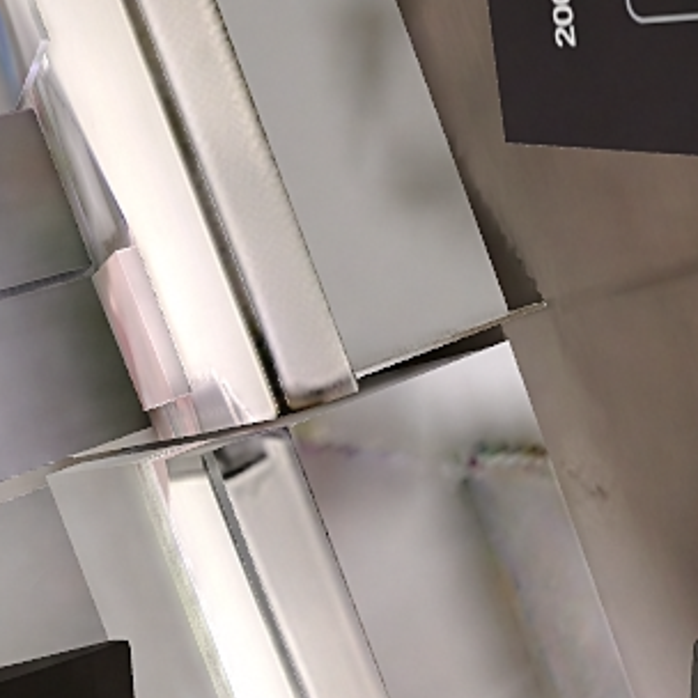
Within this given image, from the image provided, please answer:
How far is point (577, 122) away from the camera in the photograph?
0.842 feet

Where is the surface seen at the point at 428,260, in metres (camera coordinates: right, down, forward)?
(0.040, -0.043, 0.497)

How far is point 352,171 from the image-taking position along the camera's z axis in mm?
488

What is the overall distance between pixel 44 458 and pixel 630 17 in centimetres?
42.3

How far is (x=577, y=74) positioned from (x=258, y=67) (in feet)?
0.83

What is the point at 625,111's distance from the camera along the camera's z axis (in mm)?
241

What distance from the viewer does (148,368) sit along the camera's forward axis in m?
0.52

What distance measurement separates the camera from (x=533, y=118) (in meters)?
0.27

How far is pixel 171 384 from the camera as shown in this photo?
496 mm

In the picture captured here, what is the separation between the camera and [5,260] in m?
0.57

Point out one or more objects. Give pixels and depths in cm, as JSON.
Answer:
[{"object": "pale carton", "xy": [21, 389], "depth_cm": 56.1}, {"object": "pale pink box", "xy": [127, 295], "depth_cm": 50.4}]

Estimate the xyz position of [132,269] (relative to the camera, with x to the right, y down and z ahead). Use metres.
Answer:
(-0.102, -0.037, 0.497)

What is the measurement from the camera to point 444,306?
0.50 meters
